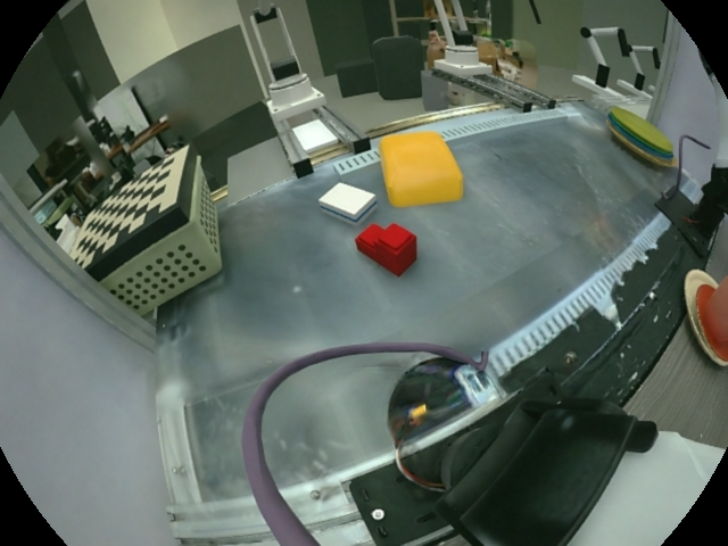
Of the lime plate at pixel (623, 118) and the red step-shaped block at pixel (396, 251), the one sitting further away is the lime plate.
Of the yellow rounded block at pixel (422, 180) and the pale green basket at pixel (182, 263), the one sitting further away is the yellow rounded block.
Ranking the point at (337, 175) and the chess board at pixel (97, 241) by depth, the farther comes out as the point at (337, 175).
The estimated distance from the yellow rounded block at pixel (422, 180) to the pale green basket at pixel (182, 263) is 32.6 centimeters.
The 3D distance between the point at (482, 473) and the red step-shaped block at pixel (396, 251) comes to 20.2 centimeters.
